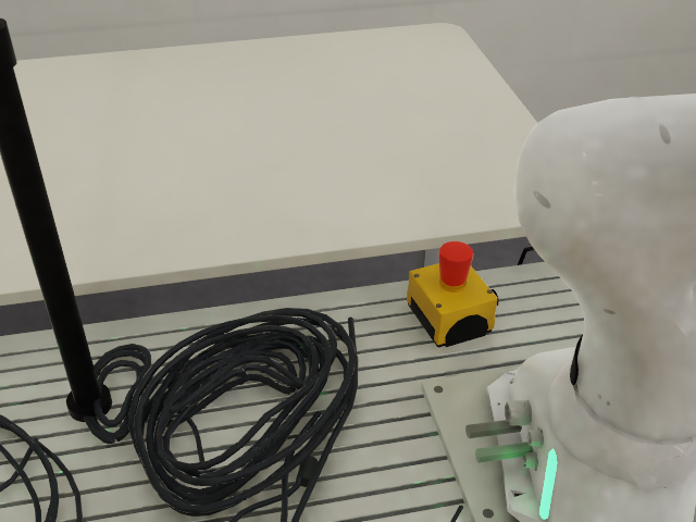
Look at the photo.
Prompt: which is nearer, the spot at pixel <184, 100> or the spot at pixel <499, 203>
Response: The spot at pixel <499, 203>.

Prompt: Let me know the depth of the spot at pixel <356, 111>.
Response: 122 cm.

Prompt: The spot at pixel <408, 138> — depth?
Response: 116 cm.

Prompt: At what distance from the camera does the spot at pixel <75, 66> appear?
Response: 133 cm.

Prompt: Give me the range from the camera to the spot at pixel <462, 63>.
Response: 134 cm.

Prompt: Can you tell how far the spot at pixel <588, 110> is from the camera?
Response: 50 cm.

